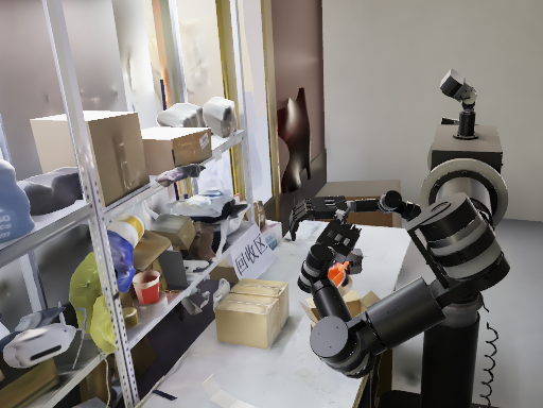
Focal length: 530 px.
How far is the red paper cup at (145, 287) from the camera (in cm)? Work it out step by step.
Actual span ≈ 7.5 cm
Edge pixels: (134, 287), (158, 287)
Span in the image = 158 - 134 = 24 px
Depth = focal length × actual span / span in the image = 530 × 7.5 / 24 = 165.6 cm
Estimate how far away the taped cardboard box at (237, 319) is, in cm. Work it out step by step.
Actual span ≈ 23.4 cm
Edge pixels: (215, 317), (279, 324)
Span in the image = √((279 - 215)² + (324 - 317)²) = 64 px
Depth = focal length × actual span / span in the image = 530 × 23.4 / 64 = 193.8 cm
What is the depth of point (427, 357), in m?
1.74
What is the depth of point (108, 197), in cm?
149.3
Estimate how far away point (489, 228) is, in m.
1.11
